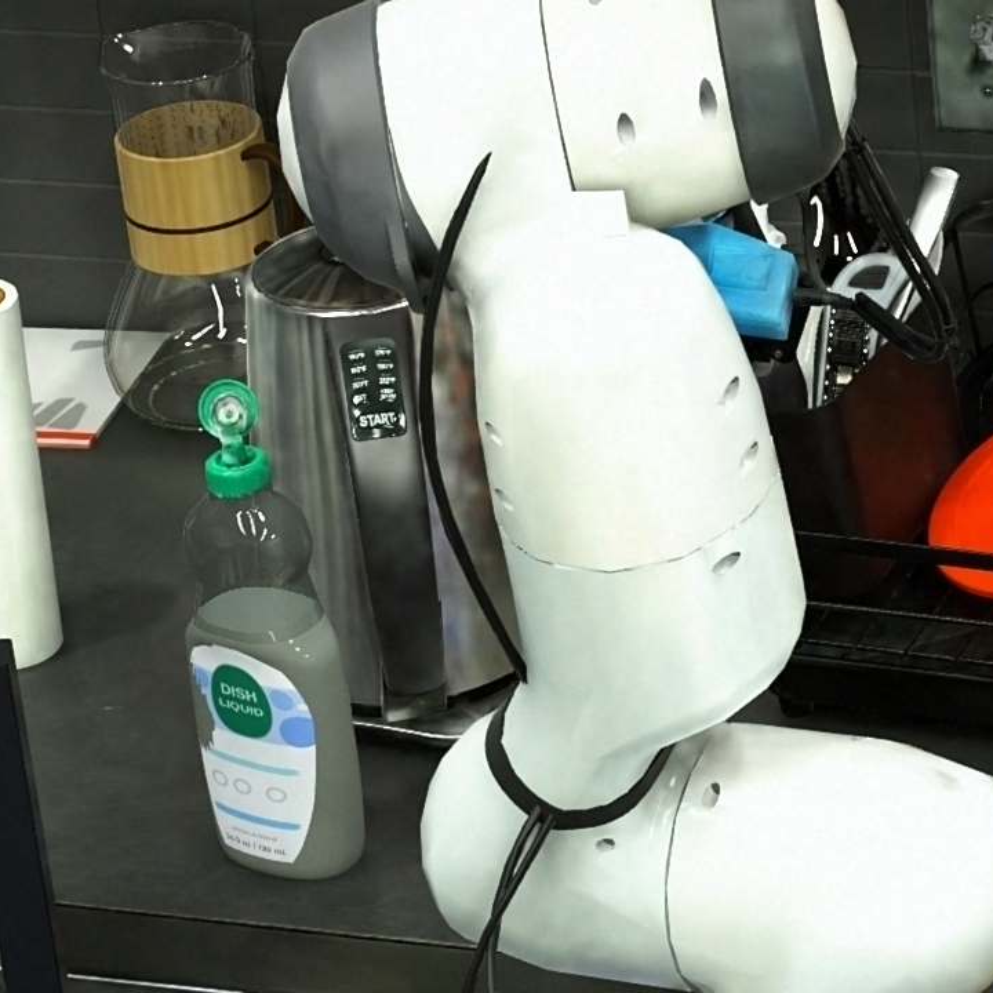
Input: What is the real-world size of the dish soap bottle located at (277, 810) at its longest? Tell me briefly.
Output: It's about 0.25 meters long.
Input: For a two-finger grasp, how wide is the dish soap bottle located at (277, 810)? Tell me briefly.
Output: Looks like 0.07 meters.
